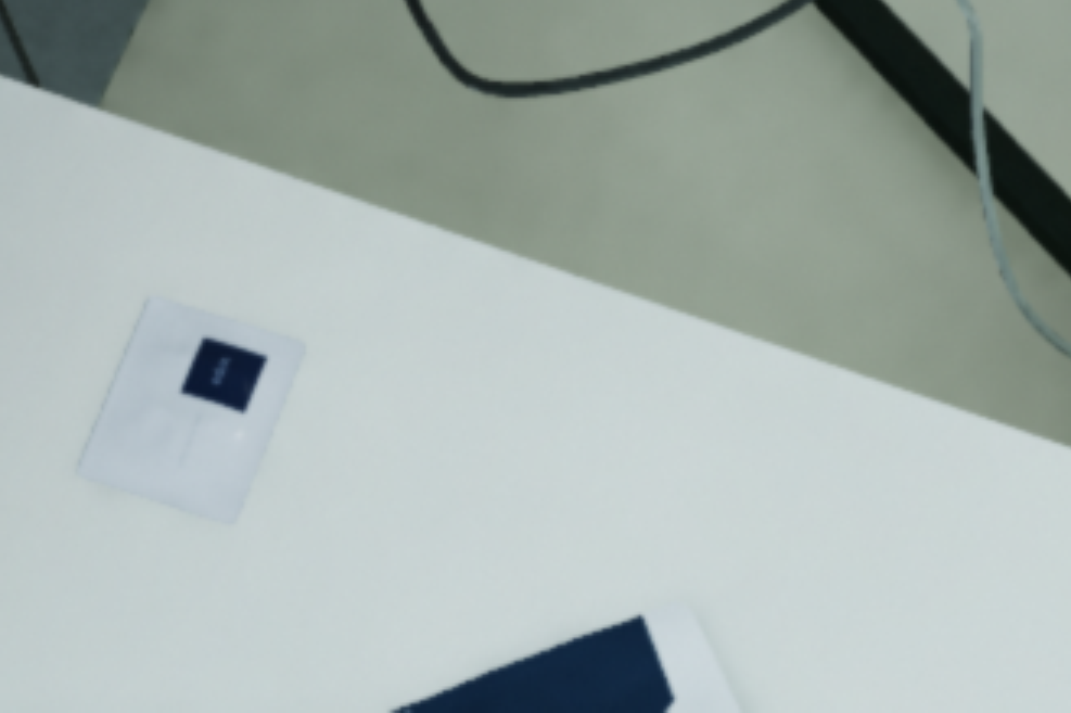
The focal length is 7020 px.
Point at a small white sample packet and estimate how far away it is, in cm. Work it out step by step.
Position in the image: (187, 405)
Edges: (154, 500), (227, 317)
Apparent span = sqrt((227 - 154)**2 + (500 - 317)**2) = 197 px
Physical span ~ 6.3 cm
Distance from the camera = focal length * physical span / apparent span = 7020 * 6.3 / 197 = 224.5 cm
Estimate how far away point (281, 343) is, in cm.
213.2
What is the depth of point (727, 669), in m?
2.080
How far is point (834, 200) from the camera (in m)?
2.969
